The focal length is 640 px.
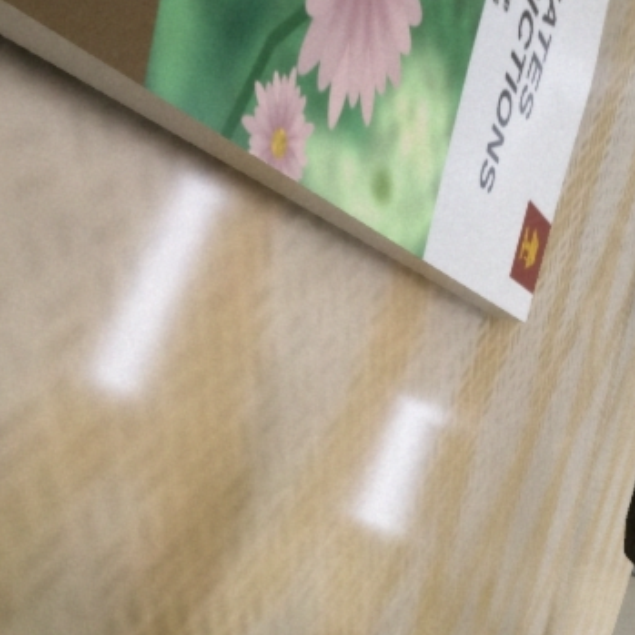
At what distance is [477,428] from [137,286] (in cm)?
20.9

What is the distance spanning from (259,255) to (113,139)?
0.048m

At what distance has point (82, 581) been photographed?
12.9cm

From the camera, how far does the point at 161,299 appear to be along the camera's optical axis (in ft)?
0.453

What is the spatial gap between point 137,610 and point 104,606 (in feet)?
0.035

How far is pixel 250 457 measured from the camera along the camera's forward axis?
6.65 inches

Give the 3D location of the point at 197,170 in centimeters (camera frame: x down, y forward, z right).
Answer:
(-3.1, 14.2, -2.6)

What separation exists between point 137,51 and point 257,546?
0.128 meters

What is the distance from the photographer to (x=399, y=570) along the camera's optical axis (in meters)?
0.257

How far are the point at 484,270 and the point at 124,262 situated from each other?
0.151 metres

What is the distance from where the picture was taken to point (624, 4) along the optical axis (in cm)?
35.8

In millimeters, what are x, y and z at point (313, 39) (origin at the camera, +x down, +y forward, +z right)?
(-57, 146, -1)

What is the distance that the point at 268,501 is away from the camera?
0.178m

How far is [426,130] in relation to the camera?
0.627ft

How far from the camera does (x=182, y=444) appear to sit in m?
0.148

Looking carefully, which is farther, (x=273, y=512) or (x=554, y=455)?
(x=554, y=455)

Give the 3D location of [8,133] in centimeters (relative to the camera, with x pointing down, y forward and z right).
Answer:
(-3.0, 10.8, -5.1)

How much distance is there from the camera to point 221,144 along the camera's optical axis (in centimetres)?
13.2

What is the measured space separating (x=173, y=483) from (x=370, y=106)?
103 millimetres
